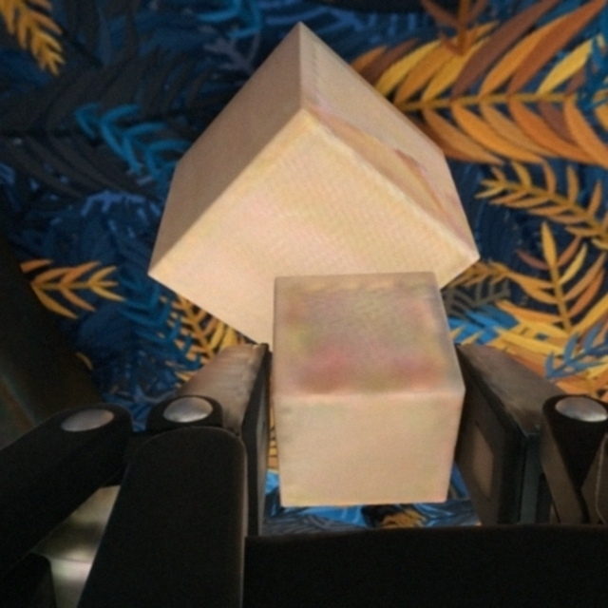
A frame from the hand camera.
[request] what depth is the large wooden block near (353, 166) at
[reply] Around 15.9 cm
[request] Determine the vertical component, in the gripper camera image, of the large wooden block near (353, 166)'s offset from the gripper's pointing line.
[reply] Up by 3.7 cm
